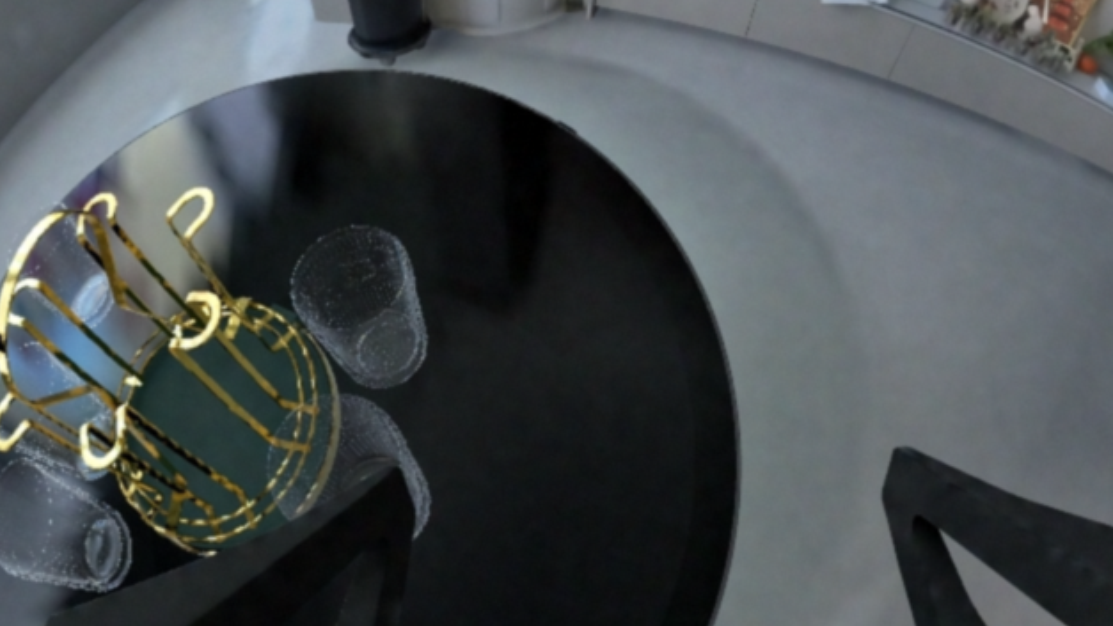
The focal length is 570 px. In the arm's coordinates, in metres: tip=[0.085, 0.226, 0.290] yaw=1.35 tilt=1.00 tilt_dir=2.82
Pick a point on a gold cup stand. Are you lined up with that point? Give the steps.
Gold cup stand: pixel (215, 401)
Where the gripper would land if lowered straight down: (585, 581)
Error right in the picture ~ -0.285 m
Error up in the picture ~ 0.098 m
Picture right, in the arm's axes = (cos(yaw), sin(yaw)) = (cos(1.35), sin(1.35)) = (0.219, 0.976)
Picture up, in the arm's axes = (-sin(yaw), cos(yaw)) = (-0.976, 0.219)
Move = error right * picture right + error up * picture up = -0.285 * (0.219, 0.976) + 0.098 * (-0.976, 0.219) = (-0.158, -0.257) m
New position = tip + move = (0.085, 0.226) + (-0.158, -0.257) = (-0.073, -0.031) m
Distance to move = sqrt((-0.158)**2 + (-0.257)**2) = 0.302 m
Lined up (within 0.02 m)? 0.302 >= 0.02, so no
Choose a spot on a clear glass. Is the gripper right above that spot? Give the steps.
Clear glass: pixel (77, 557)
Where the gripper would land if lowered straight down: (585, 581)
Error right in the picture ~ -0.334 m
Error up in the picture ~ -0.048 m, after correcting for the viewing angle (in raw pixels, the point is above the landing spot)
Picture right, in the arm's axes = (cos(yaw), sin(yaw)) = (cos(1.35), sin(1.35)) = (0.219, 0.976)
Picture up, in the arm's axes = (-sin(yaw), cos(yaw)) = (-0.976, 0.219)
Move = error right * picture right + error up * picture up = -0.334 * (0.219, 0.976) + (-0.048) * (-0.976, 0.219) = (-0.026, -0.336) m
New position = tip + move = (0.085, 0.226) + (-0.026, -0.336) = (0.059, -0.110) m
Distance to move = sqrt((-0.026)**2 + (-0.336)**2) = 0.337 m
Lined up (within 0.02 m)? 0.337 >= 0.02, so no
